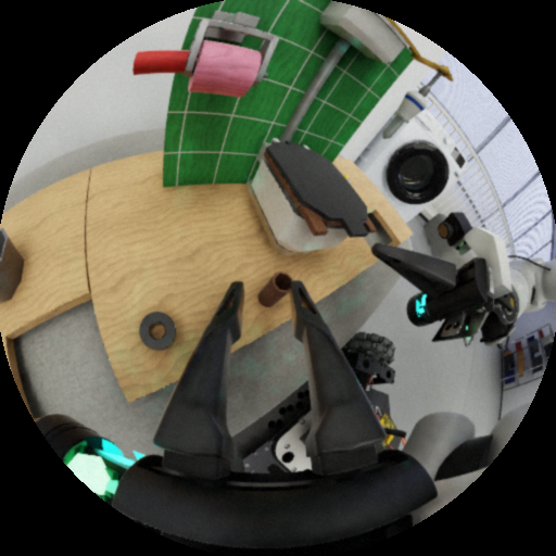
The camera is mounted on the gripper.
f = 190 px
How far is the roll at (215, 78) from me, looking through this camera?
A) 54 millimeters B) 14 millimeters C) 105 millimeters D) 27 millimeters
A) 54 millimeters
What is the Euclidean distance between the roll at (215, 78) and the ring at (166, 341)?
A) 32 millimeters B) 68 millimeters C) 144 millimeters D) 304 millimeters
C) 144 millimeters
Which is the closer of the two, the washing machine door at (417, 176) or the hollow brown cylinder at (275, 288)?
A) the hollow brown cylinder B) the washing machine door
A) the hollow brown cylinder
Say the depth of pixel (159, 199).
A) 147 millimeters B) 73 millimeters
A) 147 millimeters
Depth of the ring at (166, 341) from the viewer?
A) 53 millimeters B) 99 millimeters C) 28 millimeters
B) 99 millimeters
Need the closer of pixel (231, 380) and pixel (273, 430) to the camera.
A) pixel (273, 430) B) pixel (231, 380)
B) pixel (231, 380)
Distance, the washing machine door at (417, 176) to the hollow brown cylinder at (275, 288)?
A) 1260 millimeters B) 2509 millimeters
A) 1260 millimeters
what is distance of the white tapered cylinder at (409, 106) to the camera
A) 92 millimeters B) 59 millimeters
A) 92 millimeters
